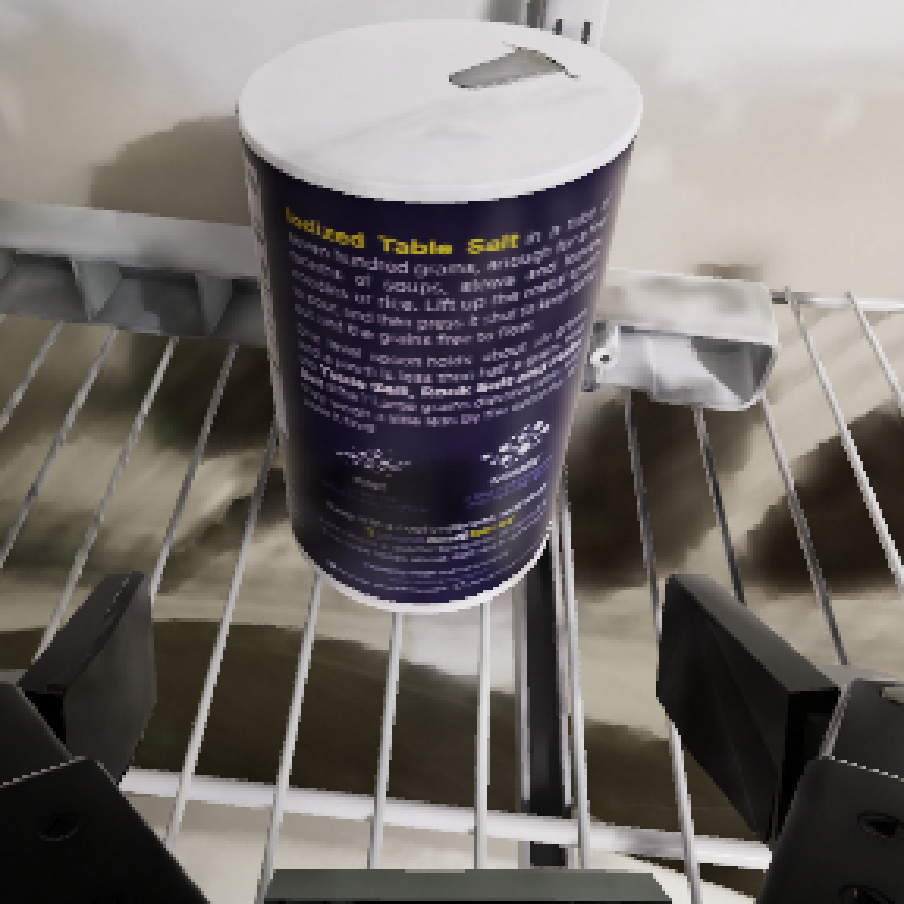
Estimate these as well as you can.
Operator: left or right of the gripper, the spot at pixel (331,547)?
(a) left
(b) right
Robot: a
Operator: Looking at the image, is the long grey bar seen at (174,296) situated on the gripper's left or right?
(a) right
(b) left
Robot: b
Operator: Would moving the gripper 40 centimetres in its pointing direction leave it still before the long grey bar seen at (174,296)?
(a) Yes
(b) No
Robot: b
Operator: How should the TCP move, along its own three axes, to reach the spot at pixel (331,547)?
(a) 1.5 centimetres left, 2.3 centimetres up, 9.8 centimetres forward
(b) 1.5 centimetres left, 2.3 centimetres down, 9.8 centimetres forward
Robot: b
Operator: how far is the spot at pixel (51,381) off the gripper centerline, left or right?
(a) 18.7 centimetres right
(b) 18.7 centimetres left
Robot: b
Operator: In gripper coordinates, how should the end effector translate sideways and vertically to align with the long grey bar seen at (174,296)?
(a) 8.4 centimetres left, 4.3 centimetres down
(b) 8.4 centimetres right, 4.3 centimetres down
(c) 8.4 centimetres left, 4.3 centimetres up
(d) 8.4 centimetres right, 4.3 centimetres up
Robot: c
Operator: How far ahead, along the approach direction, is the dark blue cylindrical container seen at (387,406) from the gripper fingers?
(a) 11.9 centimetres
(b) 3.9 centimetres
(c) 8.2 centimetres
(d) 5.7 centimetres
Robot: d
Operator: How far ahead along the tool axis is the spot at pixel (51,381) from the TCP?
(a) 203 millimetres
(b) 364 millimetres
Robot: b
